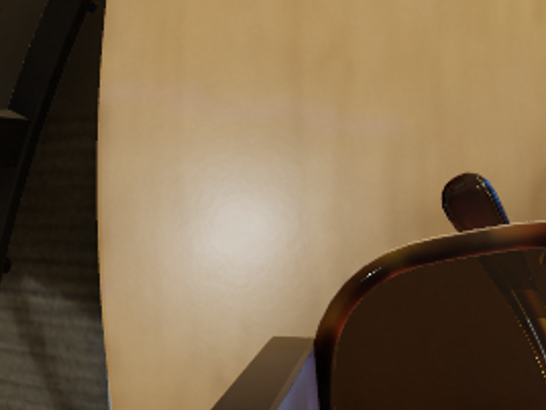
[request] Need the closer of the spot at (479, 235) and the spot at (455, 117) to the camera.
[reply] The spot at (479, 235)
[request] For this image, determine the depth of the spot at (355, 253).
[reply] About 13.1 cm
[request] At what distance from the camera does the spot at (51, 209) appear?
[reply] About 101.6 cm
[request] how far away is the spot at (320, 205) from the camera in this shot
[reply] About 13.3 cm
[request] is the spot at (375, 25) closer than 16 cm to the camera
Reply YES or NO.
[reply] YES
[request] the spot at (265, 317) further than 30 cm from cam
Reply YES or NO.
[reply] NO
